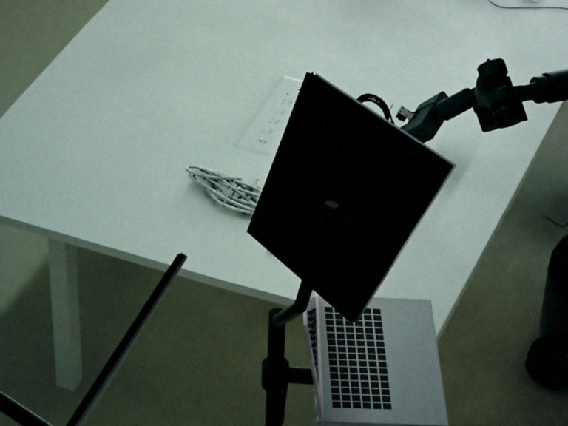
**how far between the point at (335, 239) and the black rectangular panel at (324, 181)
Report lengths in feet.**
0.3

**how far between the white coiled cable at (251, 186) and the point at (365, 313)
Report lengths in feet.**
2.1

**how far between the point at (78, 327) and the point at (250, 106)
Report lengths in feet.**
2.4

**how far between the point at (412, 293) and the point at (285, 100)
Report lengths in feet.**
2.5

**Quick one: how much further out is the white coiled cable at (251, 186) than the black rectangular panel at (324, 181) in feet?**
3.5

**Along the viewing direction, how far away is the point at (365, 313) in feet?**
12.7

**Estimate how far from the lens the point at (335, 239) is. Report lengths in feet.**
10.9

